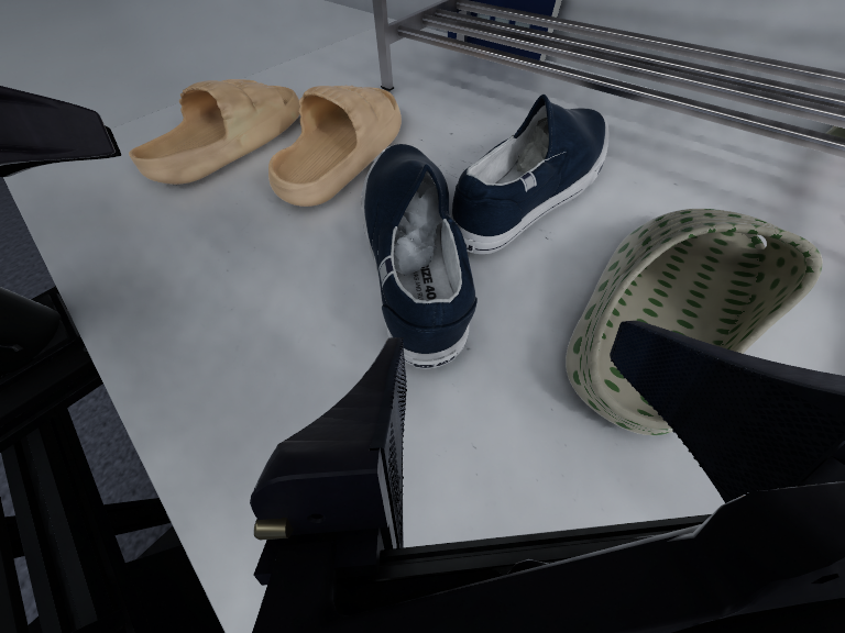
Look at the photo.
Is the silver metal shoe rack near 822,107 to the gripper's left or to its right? Right
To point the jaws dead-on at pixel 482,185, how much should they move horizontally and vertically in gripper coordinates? Right 1.9 centimetres and up 6.3 centimetres
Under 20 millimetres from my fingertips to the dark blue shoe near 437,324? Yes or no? No
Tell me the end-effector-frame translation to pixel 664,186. Right 27.2 centimetres, up 5.9 centimetres and forward 23.7 centimetres
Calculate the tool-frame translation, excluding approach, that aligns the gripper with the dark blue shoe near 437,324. Left 2.7 centimetres and down 1.2 centimetres
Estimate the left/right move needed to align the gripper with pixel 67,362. Left 35.0 centimetres
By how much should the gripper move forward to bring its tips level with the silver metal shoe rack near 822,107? 19.6 centimetres
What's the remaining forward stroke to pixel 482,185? 13.6 centimetres
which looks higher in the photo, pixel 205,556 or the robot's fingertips The robot's fingertips
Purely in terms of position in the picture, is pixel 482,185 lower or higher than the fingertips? Higher
